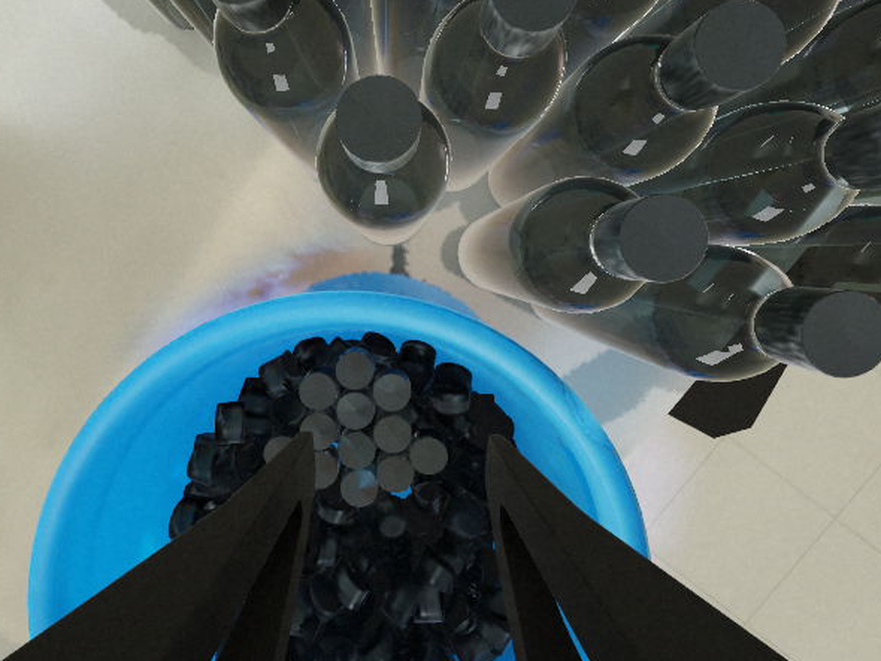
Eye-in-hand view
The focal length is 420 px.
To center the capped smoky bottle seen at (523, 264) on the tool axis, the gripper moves 5.4 centimeters to the right and 1.5 centimeters up.
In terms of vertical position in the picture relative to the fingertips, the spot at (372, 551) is further down.
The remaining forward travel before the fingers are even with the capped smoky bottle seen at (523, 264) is 9.4 centimeters.
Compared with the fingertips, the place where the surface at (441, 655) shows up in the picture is lower.
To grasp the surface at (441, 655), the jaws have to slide right.
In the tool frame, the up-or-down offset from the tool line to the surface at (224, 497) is 20.2 centimeters down.
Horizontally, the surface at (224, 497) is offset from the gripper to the left.
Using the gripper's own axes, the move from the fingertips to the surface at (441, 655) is 3.3 centimeters to the right, 28.6 centimeters down and 10.3 centimeters forward.
